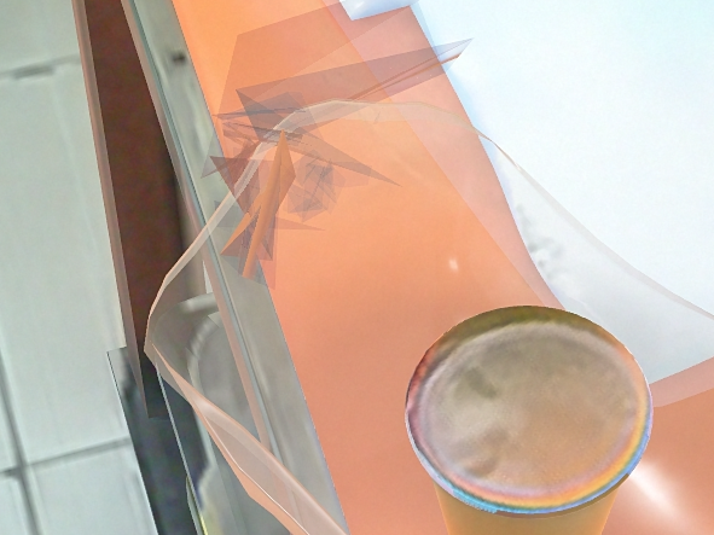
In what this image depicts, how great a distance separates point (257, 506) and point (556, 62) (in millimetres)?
564

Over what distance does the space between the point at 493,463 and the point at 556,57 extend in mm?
279

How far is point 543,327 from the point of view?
41.14 inches

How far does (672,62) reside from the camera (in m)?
1.219

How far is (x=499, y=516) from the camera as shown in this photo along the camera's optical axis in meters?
1.014

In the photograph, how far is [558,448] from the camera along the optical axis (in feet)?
3.331

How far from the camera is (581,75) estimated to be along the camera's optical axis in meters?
1.225

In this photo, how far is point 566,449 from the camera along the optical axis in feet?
3.329

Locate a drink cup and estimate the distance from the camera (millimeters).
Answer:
(534, 474), 1009 millimeters

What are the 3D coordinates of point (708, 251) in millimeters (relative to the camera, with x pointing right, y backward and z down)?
(151, -1171, -7)

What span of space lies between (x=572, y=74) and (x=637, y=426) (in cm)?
25.4

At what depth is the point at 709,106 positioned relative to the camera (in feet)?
3.955

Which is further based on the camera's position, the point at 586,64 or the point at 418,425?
the point at 586,64

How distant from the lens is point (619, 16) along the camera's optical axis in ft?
4.053

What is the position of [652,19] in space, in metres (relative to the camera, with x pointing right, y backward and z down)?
(0.133, -1.231, -0.111)

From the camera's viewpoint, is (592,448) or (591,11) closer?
(592,448)

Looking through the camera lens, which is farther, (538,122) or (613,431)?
(538,122)
